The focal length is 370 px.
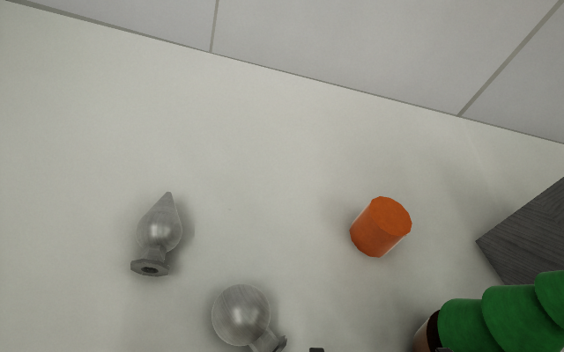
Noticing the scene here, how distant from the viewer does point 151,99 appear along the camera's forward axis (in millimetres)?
386

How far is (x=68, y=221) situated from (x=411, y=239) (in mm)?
311

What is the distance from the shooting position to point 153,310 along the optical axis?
0.255 meters

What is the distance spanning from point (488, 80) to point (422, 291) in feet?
1.185

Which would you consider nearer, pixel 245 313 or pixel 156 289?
pixel 245 313

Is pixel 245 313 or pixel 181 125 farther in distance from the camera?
pixel 181 125

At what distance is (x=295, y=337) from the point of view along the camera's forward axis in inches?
10.81

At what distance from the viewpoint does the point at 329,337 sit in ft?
0.929

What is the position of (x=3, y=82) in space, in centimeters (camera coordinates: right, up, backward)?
(-25.5, 8.6, -33.8)

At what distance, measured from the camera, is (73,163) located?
30.8 centimetres

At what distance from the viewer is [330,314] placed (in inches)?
11.64

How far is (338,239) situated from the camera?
1.140ft

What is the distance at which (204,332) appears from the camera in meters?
0.256

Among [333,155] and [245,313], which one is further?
[333,155]

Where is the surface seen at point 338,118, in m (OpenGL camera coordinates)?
(0.073, 0.074, -0.475)

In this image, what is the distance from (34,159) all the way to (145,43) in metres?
0.210

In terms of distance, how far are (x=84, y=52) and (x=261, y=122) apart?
0.205 meters
